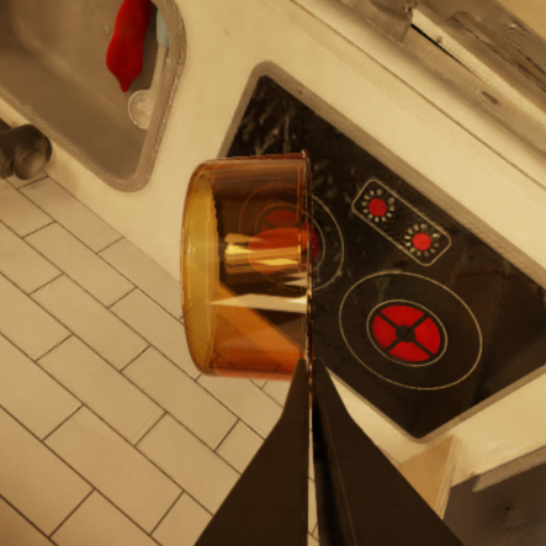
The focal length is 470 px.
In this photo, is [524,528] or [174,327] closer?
[174,327]

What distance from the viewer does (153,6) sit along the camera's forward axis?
40.6 cm

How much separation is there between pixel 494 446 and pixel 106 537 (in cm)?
29.5

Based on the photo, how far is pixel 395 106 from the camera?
0.924 feet

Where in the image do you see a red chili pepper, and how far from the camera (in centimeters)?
[133, 5], 38.9 centimeters

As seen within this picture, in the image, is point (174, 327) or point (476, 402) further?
point (174, 327)

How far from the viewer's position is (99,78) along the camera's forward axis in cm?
47.5

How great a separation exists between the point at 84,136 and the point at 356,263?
28.5 centimetres

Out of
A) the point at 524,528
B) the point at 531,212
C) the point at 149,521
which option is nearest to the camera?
the point at 531,212

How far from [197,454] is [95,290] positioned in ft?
0.552

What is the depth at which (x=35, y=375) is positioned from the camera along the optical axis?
0.353 meters

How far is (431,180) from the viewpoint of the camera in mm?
292

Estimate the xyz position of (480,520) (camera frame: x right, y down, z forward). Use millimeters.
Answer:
(268, 321, 598)

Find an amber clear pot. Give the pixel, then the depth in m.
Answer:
(224, 252), 0.135 m

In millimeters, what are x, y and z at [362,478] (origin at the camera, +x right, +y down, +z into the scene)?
(18, 41, 93)

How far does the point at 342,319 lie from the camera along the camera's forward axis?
14.92 inches

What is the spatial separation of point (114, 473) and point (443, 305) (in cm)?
26.0

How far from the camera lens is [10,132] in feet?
1.401

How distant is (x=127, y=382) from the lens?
378mm
